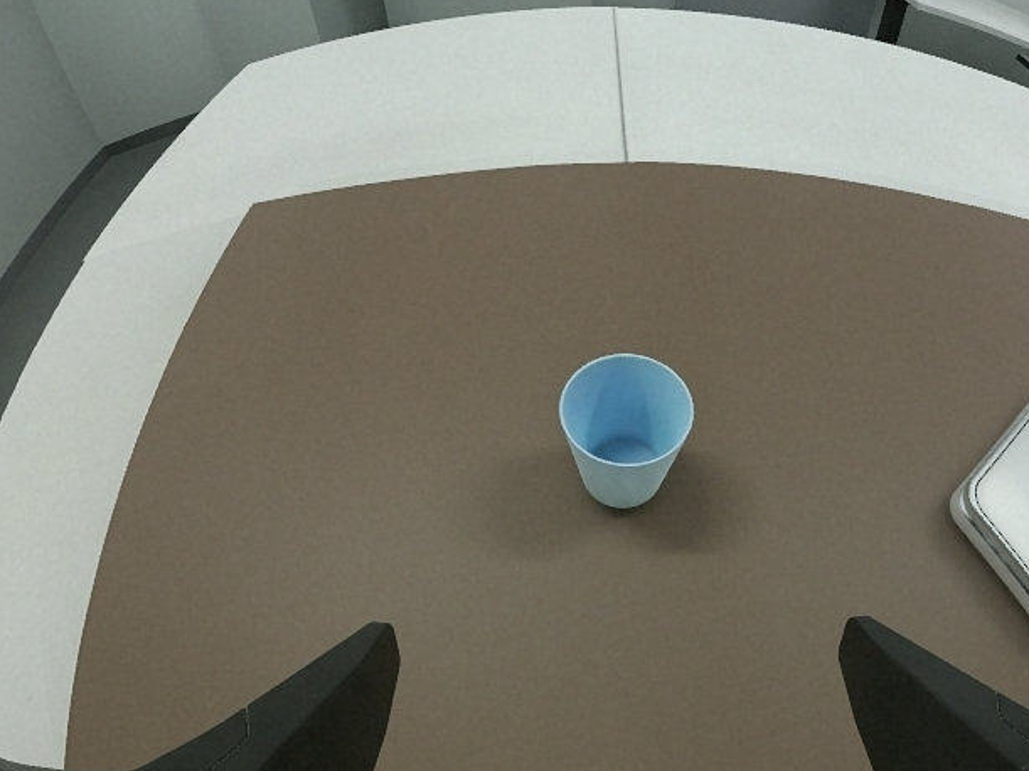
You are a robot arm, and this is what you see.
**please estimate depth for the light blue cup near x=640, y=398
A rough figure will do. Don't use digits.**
Thirty-six centimetres.

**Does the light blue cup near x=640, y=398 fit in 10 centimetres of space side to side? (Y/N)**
Y.

